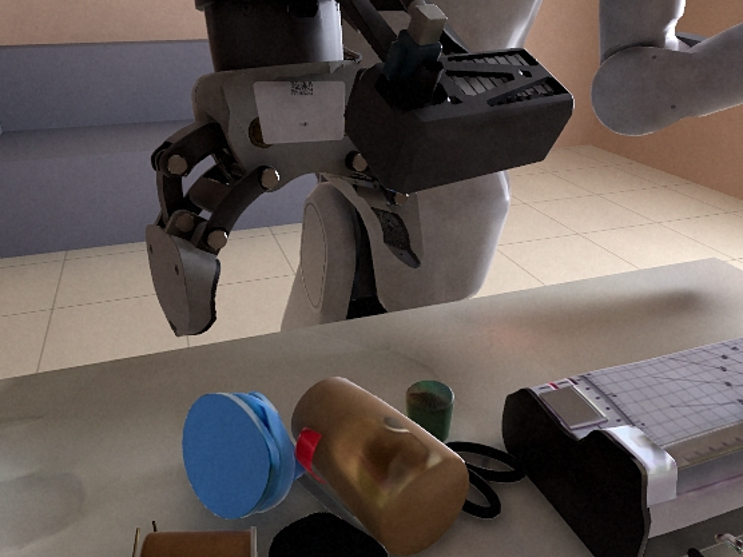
the blue disc at [254, 448], width
[cm] -> 6.9 cm
How far off is the blue disc at [254, 448] from the red strip at [306, 441]? [cm] -> 3.7 cm
